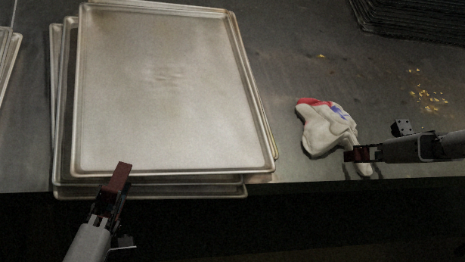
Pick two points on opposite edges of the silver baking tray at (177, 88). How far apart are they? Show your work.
Physical size: about 33.3 cm
Edges: (74, 90), (253, 90)
Size in pixels = 253 - 74 = 179 px
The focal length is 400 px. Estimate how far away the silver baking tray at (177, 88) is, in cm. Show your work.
Depth = focal length * physical size / size in pixels = 400 * 33.3 / 179 = 74.4 cm
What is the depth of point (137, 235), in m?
1.326
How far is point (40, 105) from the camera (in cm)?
75.2
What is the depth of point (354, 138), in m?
0.808
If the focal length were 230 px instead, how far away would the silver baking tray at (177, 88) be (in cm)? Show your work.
Depth = focal length * physical size / size in pixels = 230 * 33.3 / 179 = 42.8 cm
